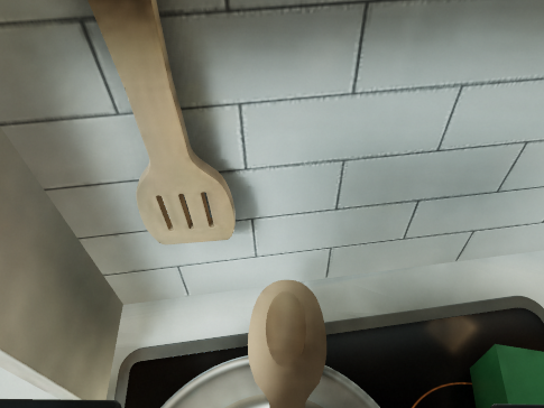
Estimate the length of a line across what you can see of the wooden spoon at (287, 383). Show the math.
Real span ≈ 2.7 cm
Endpoints: (256, 383), (318, 383)
Span in pixels = 318 − 256 = 62 px
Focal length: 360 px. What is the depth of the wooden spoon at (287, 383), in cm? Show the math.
Distance = focal length × real span ÷ span in pixels = 360 × 2.7 ÷ 62 = 15.7 cm
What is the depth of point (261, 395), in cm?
20.2
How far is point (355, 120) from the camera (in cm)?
16.7
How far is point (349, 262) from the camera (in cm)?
25.4
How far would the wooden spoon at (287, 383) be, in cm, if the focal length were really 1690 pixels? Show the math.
Distance = focal length × real span ÷ span in pixels = 1690 × 2.7 ÷ 62 = 73.6 cm
